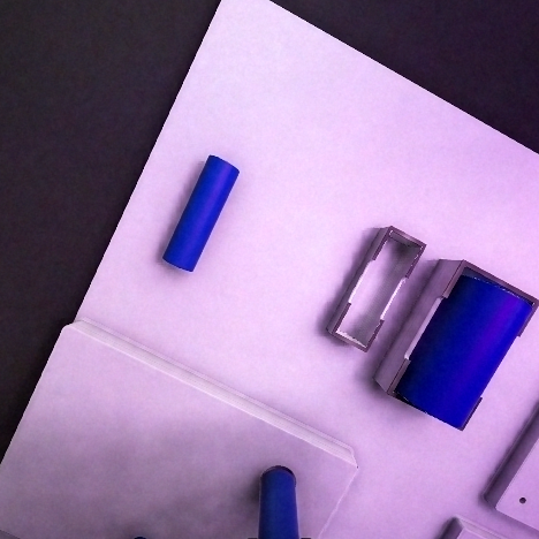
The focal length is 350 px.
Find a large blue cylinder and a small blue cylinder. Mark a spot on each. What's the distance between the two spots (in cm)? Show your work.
Large blue cylinder: pixel (460, 379), depth ~ 14.0 cm
Small blue cylinder: pixel (190, 228), depth ~ 15.0 cm
Gap across the image ~ 12.6 cm
Depth gap = 15.0 - 14.0 = 1.0 cm
Distance = sqrt(gap across the image**2 + depth gap**2) = sqrt(12.6**2 + 1.0**2) = 12.6 cm
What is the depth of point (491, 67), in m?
0.164
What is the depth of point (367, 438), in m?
0.178
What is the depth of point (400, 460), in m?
0.180
